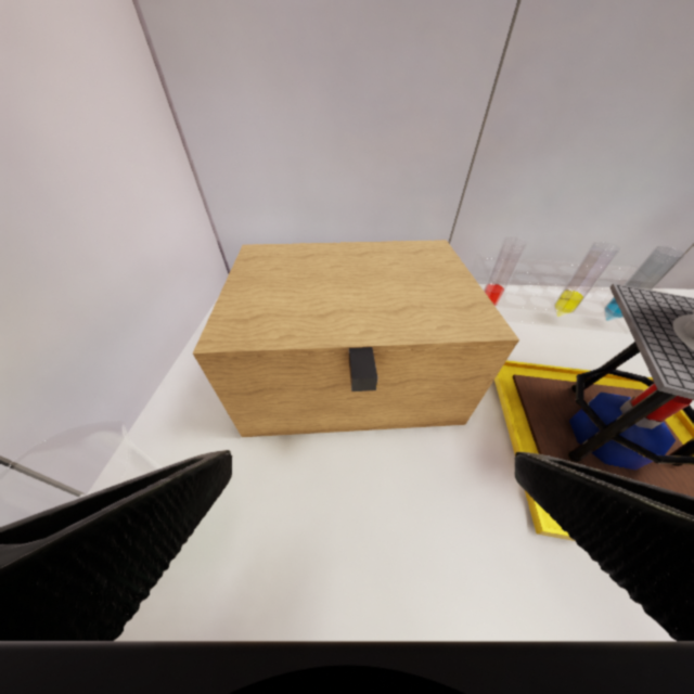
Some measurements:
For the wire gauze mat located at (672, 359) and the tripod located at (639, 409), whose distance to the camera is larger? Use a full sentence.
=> In terms of distance to the camera, between the wire gauze mat located at (672, 359) and the tripod located at (639, 409) the larger belongs to the tripod.
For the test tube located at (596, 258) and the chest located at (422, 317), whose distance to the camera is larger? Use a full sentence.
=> In terms of distance to the camera, between the test tube located at (596, 258) and the chest located at (422, 317) the larger belongs to the test tube.
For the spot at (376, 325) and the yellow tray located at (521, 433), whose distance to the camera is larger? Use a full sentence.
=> In terms of distance to the camera, between the spot at (376, 325) and the yellow tray located at (521, 433) the larger belongs to the yellow tray located at (521, 433).
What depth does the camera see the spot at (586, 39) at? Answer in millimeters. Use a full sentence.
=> From where the picture was taken, the spot at (586, 39) is about 299 millimeters away.
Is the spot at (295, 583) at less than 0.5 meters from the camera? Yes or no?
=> yes
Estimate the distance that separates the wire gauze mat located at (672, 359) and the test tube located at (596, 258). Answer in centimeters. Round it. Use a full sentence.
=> The real-world distance between the wire gauze mat located at (672, 359) and the test tube located at (596, 258) is approximately 24 centimeters.
